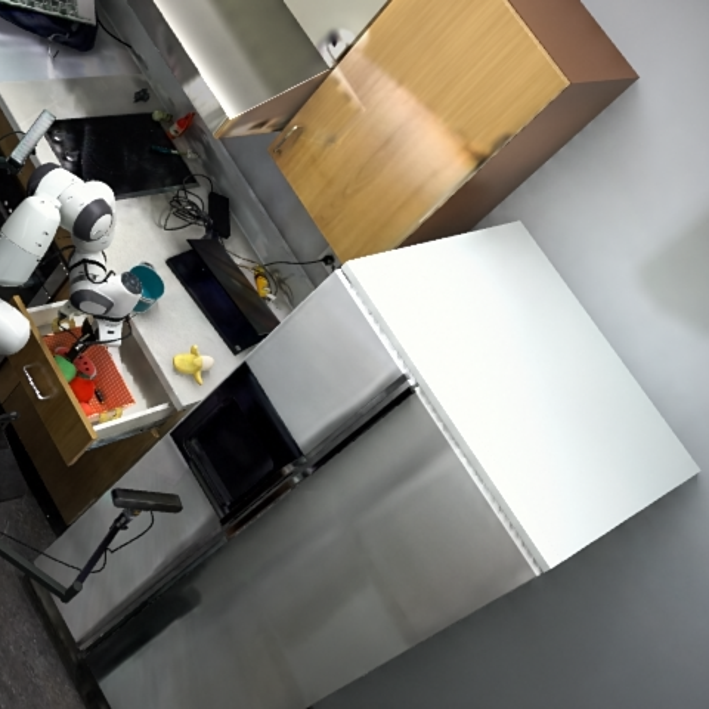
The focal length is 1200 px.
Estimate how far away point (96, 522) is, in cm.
338.1
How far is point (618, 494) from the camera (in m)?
2.656
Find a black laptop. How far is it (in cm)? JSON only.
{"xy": [244, 305], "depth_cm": 348.5}
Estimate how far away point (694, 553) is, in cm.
296.8
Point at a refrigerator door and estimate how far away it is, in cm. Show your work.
Pixel: (392, 502)
Edges: (244, 515), (354, 680)
Size in the image = sqrt((354 - 244)^2 + (680 - 515)^2) = 198 px
Actual size: about 46.1 cm
Distance = focal length * actual size / size in the image = 1200 * 46.1 / 198 = 279.4 cm
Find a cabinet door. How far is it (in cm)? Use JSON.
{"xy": [378, 151], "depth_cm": 297.7}
